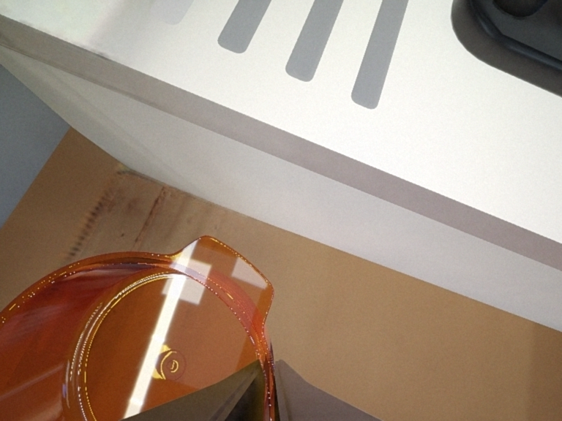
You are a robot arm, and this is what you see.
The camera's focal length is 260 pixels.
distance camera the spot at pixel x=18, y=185 10.3 centimeters
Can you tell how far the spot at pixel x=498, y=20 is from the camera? 7.0 centimeters
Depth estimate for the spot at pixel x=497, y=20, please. 7.0 centimeters
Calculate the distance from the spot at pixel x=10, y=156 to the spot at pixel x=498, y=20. 16.2 centimeters
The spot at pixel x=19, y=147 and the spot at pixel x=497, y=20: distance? 16.0 centimeters
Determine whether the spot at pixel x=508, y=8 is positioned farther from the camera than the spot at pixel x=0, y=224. no
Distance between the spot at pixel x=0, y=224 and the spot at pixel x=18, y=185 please 1.6 centimeters
